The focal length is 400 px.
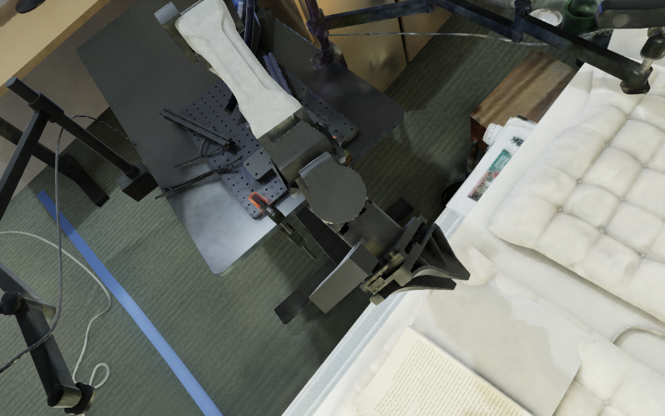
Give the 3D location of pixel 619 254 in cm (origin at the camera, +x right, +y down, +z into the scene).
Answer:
(42.0, 6.8, 59.3)

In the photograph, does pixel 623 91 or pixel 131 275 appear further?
pixel 131 275

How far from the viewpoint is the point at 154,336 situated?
169.7cm

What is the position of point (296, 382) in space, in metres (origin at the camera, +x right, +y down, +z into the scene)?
(-0.128, 0.619, 1.436)

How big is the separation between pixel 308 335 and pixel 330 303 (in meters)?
1.140

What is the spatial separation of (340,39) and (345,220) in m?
1.340

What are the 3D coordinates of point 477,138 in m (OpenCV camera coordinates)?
(0.580, -0.276, 1.616)

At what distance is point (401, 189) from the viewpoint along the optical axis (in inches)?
65.72

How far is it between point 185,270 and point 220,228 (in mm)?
1020

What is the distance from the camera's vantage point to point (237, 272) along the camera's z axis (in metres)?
1.721

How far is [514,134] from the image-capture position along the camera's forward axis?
40.06 inches

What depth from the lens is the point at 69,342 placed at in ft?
5.955

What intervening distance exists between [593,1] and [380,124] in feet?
4.438

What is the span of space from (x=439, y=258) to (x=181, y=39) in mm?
424

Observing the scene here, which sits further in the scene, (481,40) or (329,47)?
(481,40)

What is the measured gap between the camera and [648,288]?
0.557 metres

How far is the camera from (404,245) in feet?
1.443

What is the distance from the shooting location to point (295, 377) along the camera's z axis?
1446 mm

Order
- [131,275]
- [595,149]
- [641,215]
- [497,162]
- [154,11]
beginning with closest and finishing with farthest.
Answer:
1. [641,215]
2. [595,149]
3. [497,162]
4. [154,11]
5. [131,275]

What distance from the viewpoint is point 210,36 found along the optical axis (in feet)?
1.573

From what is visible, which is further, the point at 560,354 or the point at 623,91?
the point at 623,91

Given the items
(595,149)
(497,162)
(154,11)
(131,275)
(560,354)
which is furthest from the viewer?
(131,275)

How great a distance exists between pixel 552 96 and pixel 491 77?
1.222ft
